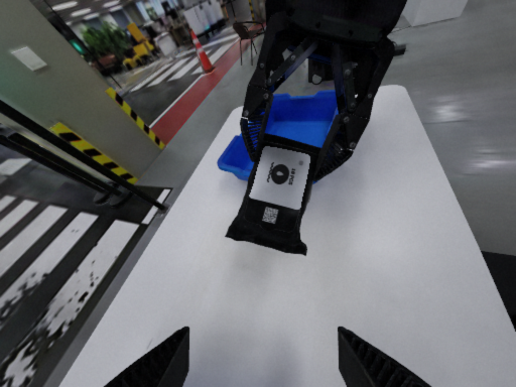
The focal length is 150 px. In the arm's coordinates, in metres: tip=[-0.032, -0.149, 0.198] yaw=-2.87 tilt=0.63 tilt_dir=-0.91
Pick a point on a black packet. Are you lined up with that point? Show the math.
Black packet: at (282, 162)
Going straight down, the gripper lands at: (288, 313)
Gap right in the image ~ 0.031 m (measured parallel to the ground, though from here the point appears left of the landing spot)
Gap up in the image ~ 0.136 m
Image right, in the arm's axes = (cos(yaw), sin(yaw)) = (cos(-2.87), sin(-2.87)) = (-0.963, -0.268)
Image up, in the arm's axes = (-sin(yaw), cos(yaw)) = (0.268, -0.963)
Move = gap right * image right + gap up * image up = 0.031 * (-0.963, -0.268) + 0.136 * (0.268, -0.963) = (0.007, -0.139) m
Target = tip + move = (-0.032, -0.149) + (0.007, -0.139) = (-0.025, -0.288) m
Distance to move = sqrt(0.007**2 + (-0.139)**2) = 0.139 m
Lined up (within 0.02 m)? 0.139 >= 0.02, so no
